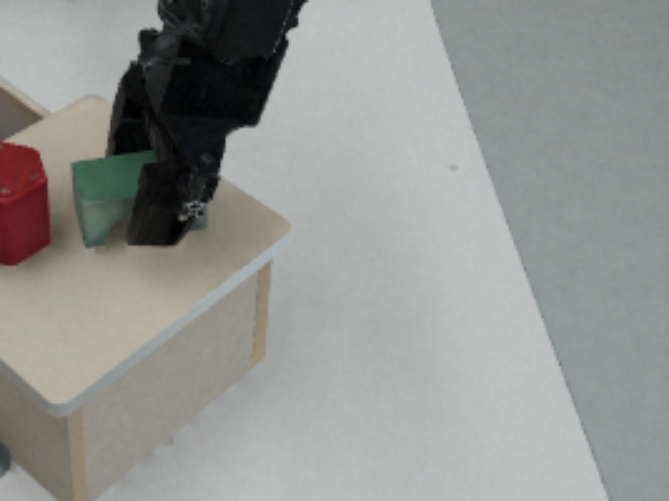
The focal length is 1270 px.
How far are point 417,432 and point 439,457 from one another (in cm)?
1.8

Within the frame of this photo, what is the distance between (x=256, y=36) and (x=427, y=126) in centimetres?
35.4

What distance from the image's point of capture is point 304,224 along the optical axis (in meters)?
0.767

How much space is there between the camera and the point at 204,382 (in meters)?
0.645

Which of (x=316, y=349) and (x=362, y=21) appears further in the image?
(x=362, y=21)

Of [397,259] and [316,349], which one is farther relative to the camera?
[397,259]

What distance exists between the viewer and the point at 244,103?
55.1 cm

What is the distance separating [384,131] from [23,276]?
32.7 cm

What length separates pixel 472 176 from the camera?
0.812 meters

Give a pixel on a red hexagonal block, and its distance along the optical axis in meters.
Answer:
(21,226), 0.562 meters

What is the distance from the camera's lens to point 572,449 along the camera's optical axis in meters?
0.671

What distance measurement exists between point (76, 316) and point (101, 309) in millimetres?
12

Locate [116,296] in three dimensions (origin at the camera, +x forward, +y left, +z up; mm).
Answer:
(571, 99, -21)

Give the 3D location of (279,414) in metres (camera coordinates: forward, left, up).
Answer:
(0.666, 0.029, -0.085)

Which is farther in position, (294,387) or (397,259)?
(397,259)

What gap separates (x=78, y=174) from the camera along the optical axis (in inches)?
22.84

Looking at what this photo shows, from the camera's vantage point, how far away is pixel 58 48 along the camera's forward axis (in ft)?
2.833

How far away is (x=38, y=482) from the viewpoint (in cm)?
61.7
